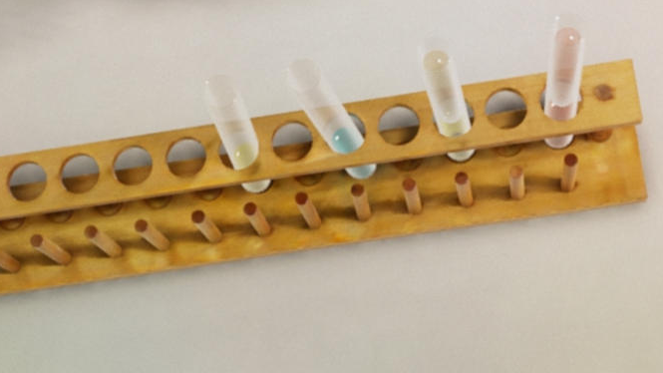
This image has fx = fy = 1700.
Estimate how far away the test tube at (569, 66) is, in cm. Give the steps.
Actual size: about 1.7 cm
Opposite edges: (548, 65), (582, 67)
Size in the image = sqrt((582 - 548)^2 + (67 - 65)^2) = 34 px
Depth = focal length * actual size / size in the image = 1700 * 1.7 / 34 = 85.0 cm
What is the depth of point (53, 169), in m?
0.924
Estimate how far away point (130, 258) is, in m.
0.983
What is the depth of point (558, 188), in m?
0.968
